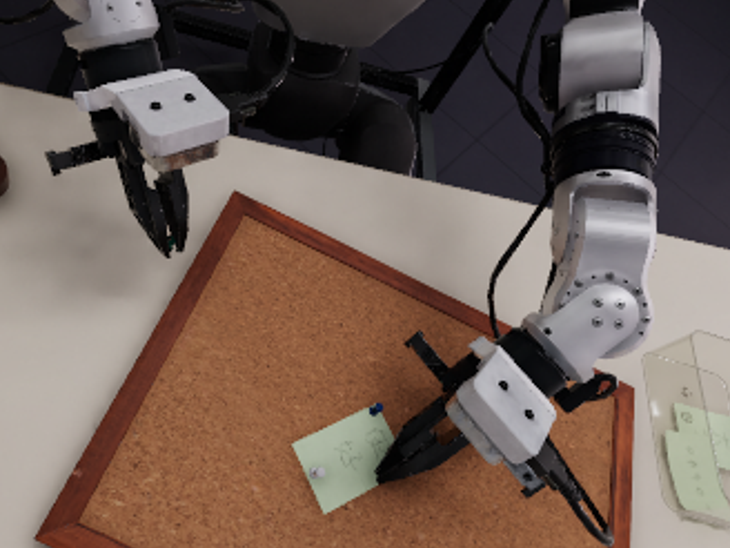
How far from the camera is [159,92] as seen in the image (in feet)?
0.966

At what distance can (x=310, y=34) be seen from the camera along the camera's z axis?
558 mm

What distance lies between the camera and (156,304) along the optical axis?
416mm

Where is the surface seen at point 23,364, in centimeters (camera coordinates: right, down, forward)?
(-24.1, 6.3, 35.8)

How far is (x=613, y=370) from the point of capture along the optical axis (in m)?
0.568

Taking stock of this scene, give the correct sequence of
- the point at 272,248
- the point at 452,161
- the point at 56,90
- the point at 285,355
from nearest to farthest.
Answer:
the point at 285,355 < the point at 272,248 < the point at 56,90 < the point at 452,161

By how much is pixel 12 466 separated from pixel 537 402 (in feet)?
1.079

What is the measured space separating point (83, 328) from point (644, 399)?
0.499 meters

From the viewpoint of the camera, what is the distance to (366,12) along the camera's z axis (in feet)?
1.737

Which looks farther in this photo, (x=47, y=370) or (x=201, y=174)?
(x=201, y=174)

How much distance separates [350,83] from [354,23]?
106 mm

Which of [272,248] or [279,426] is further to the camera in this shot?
[272,248]

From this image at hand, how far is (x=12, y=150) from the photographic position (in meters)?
0.424

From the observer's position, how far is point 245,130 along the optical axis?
1.528 m

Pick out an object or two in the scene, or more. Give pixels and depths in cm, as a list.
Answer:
- green note [359,442]: 41.8 cm

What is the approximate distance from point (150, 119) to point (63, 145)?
0.740 feet

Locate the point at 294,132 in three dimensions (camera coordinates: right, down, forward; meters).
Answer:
(-0.092, -0.175, 0.682)

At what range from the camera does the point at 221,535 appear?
0.352 metres
